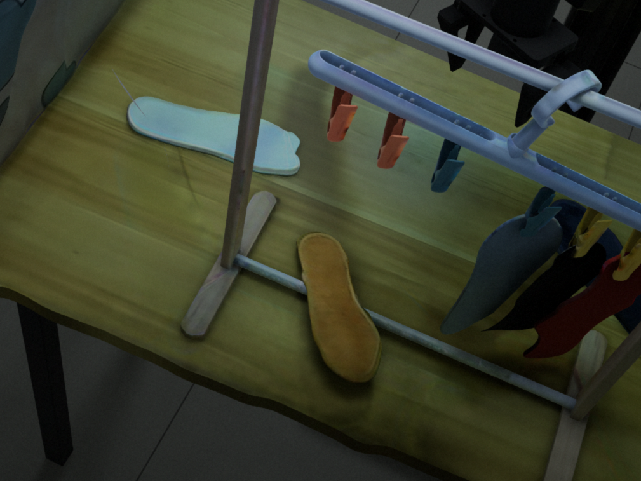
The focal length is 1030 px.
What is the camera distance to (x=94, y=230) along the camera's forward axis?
1178 millimetres

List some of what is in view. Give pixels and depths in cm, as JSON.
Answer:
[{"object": "red insole", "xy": [566, 326], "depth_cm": 106.9}, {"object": "tan insole", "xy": [328, 305], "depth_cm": 113.2}, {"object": "clothes hanger", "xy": [448, 168], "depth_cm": 84.6}, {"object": "wooden drying rack", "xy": [222, 281], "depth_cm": 115.2}]

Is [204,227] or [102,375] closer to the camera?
[204,227]

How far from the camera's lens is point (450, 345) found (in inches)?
44.81

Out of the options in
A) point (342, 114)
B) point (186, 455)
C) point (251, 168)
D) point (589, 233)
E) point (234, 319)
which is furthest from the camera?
point (186, 455)

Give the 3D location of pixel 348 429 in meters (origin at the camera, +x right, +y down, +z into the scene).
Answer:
(0.030, 0.200, 1.087)

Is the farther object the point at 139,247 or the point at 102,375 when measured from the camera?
the point at 102,375

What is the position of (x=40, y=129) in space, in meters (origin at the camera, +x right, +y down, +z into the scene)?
(-0.340, -0.135, 1.247)

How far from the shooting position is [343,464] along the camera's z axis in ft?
6.085

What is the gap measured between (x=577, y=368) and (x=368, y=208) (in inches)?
12.20

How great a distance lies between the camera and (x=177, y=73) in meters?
1.330

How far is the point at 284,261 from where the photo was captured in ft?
3.915

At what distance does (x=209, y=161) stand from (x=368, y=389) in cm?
35.0

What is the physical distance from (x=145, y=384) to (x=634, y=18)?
3.463ft

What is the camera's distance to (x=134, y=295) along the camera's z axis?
1.139 metres

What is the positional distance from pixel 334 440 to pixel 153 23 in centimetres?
86.4

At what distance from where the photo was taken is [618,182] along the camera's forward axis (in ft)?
4.391

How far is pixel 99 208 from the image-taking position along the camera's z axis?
119.6cm
